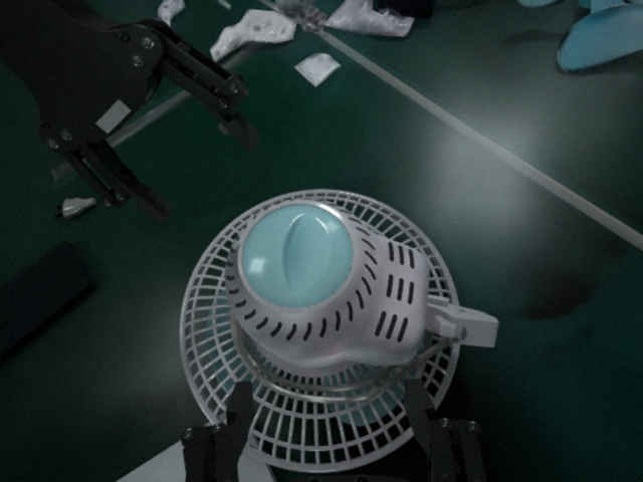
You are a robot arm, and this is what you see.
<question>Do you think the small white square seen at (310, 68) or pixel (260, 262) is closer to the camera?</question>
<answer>It looks like pixel (260, 262) is nearer.</answer>
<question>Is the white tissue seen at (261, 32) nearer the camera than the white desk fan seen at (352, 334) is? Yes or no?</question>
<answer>No</answer>
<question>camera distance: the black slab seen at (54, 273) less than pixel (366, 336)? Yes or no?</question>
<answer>No</answer>
